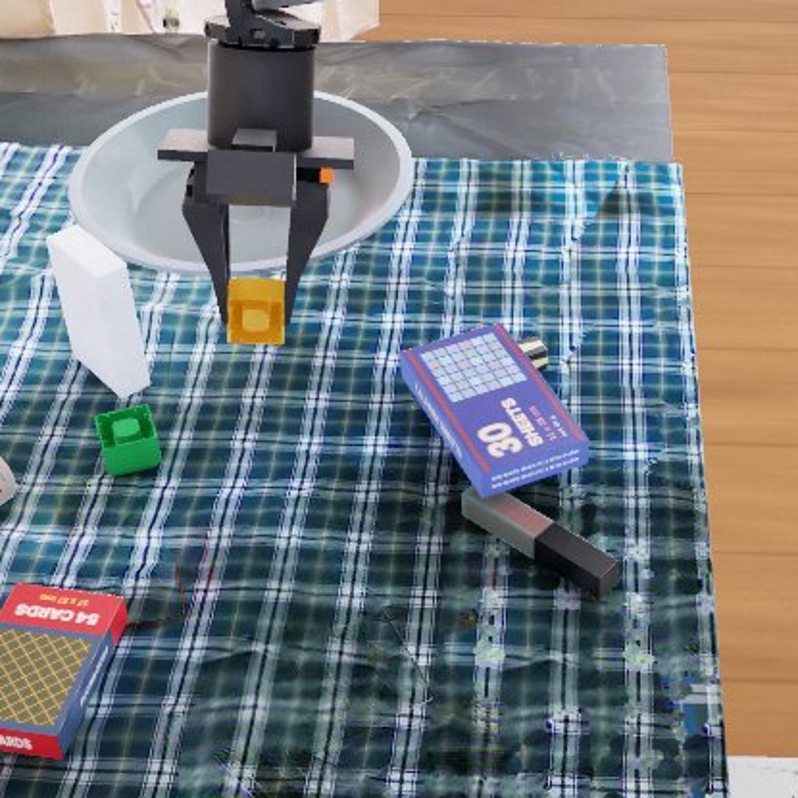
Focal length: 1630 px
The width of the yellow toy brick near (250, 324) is 3.1cm.
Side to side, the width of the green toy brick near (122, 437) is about 3.2cm.
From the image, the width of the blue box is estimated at 7.0cm.
